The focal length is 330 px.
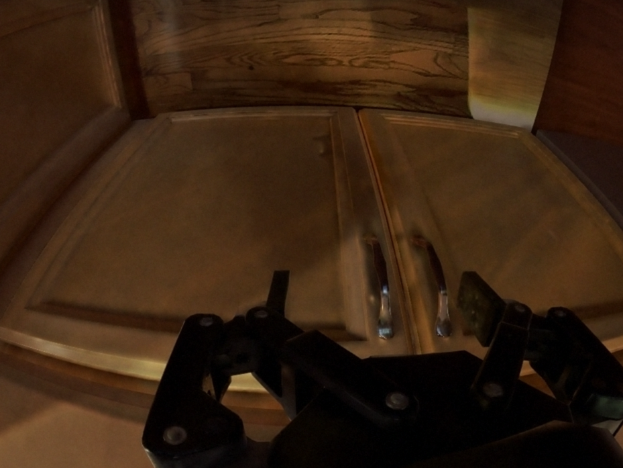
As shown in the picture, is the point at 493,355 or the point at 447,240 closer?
the point at 493,355

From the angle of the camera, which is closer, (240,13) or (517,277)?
(517,277)

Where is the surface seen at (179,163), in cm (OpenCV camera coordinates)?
(-20.9, -11.2, 48.1)

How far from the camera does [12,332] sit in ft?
0.749

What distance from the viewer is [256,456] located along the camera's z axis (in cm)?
6.3

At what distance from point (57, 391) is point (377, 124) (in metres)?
0.603

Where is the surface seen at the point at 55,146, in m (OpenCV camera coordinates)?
(-0.424, -0.145, 0.411)

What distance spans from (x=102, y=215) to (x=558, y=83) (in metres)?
1.097

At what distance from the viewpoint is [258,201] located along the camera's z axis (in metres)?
0.403

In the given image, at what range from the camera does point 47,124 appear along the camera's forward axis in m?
0.383

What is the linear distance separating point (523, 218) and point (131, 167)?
60.0 cm

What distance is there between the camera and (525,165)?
0.508 meters

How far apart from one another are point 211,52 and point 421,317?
0.728m

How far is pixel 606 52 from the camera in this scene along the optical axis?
1.861 feet

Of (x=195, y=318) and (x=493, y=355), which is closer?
(x=493, y=355)

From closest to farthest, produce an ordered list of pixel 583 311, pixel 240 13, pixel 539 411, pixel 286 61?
1. pixel 539 411
2. pixel 583 311
3. pixel 240 13
4. pixel 286 61

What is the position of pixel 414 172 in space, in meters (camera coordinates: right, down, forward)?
(0.152, -0.090, 0.462)

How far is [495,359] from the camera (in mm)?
77

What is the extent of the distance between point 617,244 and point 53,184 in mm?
885

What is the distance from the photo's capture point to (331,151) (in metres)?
0.504

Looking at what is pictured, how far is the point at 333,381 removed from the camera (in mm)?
74

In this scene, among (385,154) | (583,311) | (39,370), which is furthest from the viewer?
(385,154)
